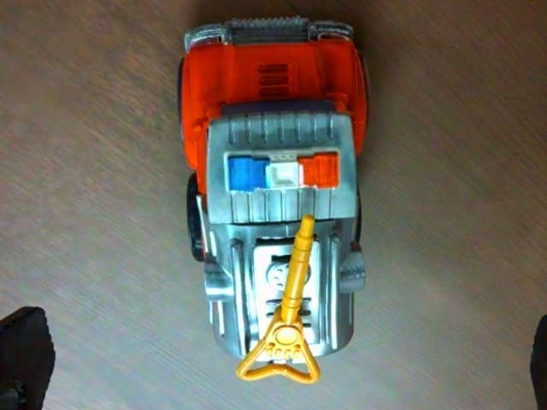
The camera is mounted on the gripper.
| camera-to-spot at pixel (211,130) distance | 13.4 cm |
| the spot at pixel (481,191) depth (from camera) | 21.9 cm |
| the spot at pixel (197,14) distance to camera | 18.3 cm |
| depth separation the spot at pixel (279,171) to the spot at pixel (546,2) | 5.7 cm |
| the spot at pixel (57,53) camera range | 18.6 cm |
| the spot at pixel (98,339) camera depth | 23.8 cm |
